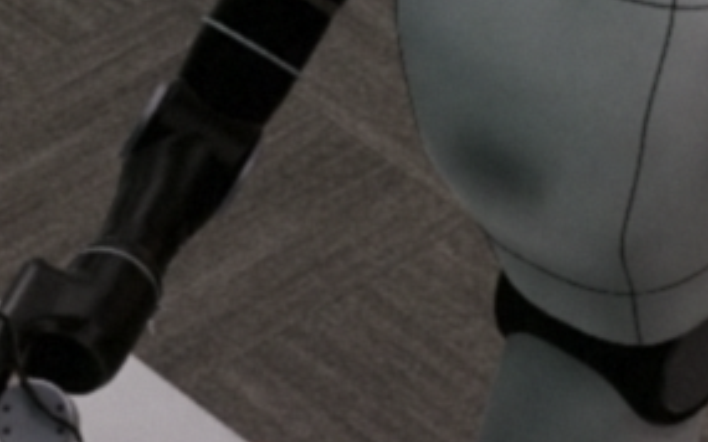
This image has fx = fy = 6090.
camera-to-surface at (597, 398) distance (meters): 4.68
distance from the surface at (68, 53) to the surface at (11, 331) (meters): 1.98
distance from the surface at (386, 60) to the surface at (440, 386) (meters): 0.51
depth reading for the surface at (105, 403) (meters): 4.77
